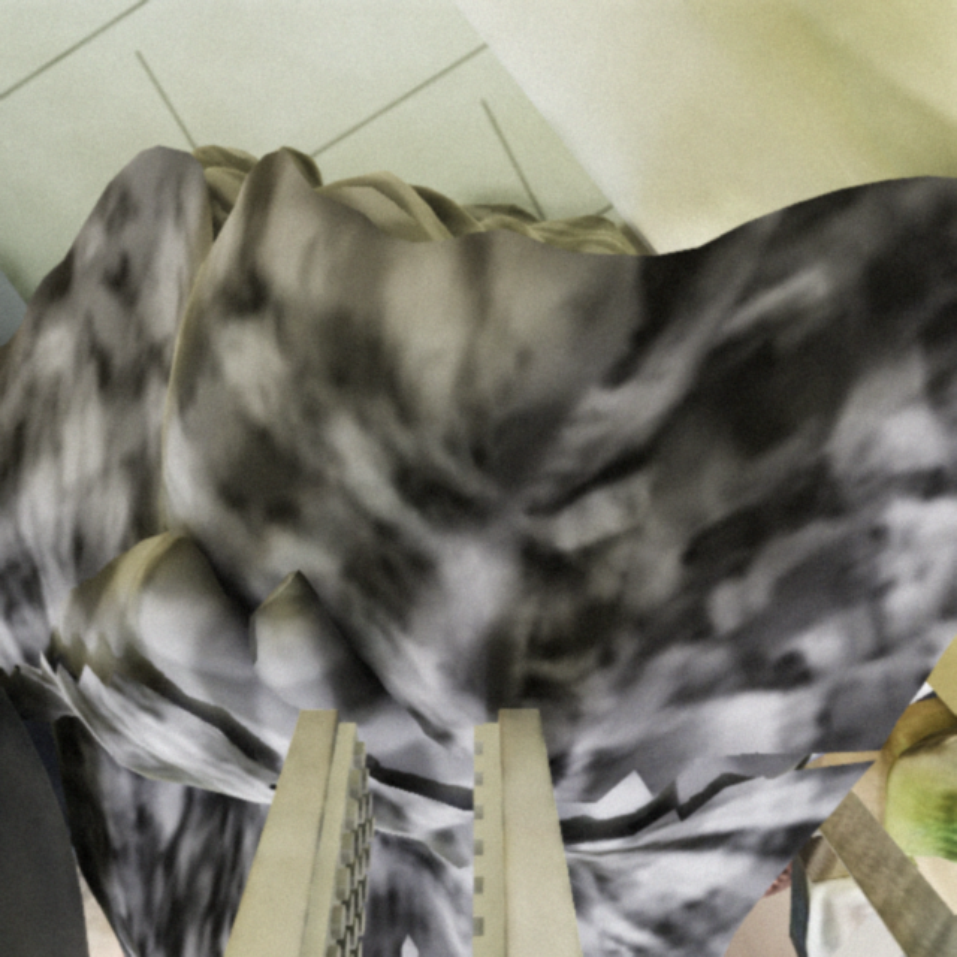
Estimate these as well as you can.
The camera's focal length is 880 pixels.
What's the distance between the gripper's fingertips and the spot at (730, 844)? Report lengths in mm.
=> approx. 65 millimeters
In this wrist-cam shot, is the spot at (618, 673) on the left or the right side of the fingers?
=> right
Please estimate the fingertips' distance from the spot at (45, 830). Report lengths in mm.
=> approx. 107 millimeters
